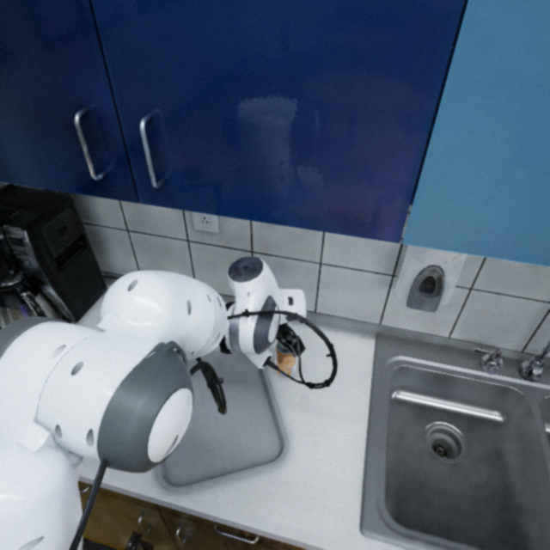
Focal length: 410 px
which of the grey arched fixture at <423, 288> and point <307, 56> does the camera see from farther away
Use a full sentence.
Of the grey arched fixture at <423, 288> and point <307, 56>, the more distant from the viewpoint is the grey arched fixture at <423, 288>.

Please report the distance between the lens and point <520, 436>. Use a full sentence.
The camera is separated from point <520, 436> by 107.0 centimeters.

For the log: distance between the grey arched fixture at <423, 288> and point <520, 436>? Use a full sentence.
The vector from the grey arched fixture at <423, 288> to point <520, 436> has a length of 49.5 centimeters.

What distance is there between point <262, 243> and point <486, 252>? Use a full sentence.
The segment joining point <262, 243> and point <486, 252> has a length of 66.8 centimeters.

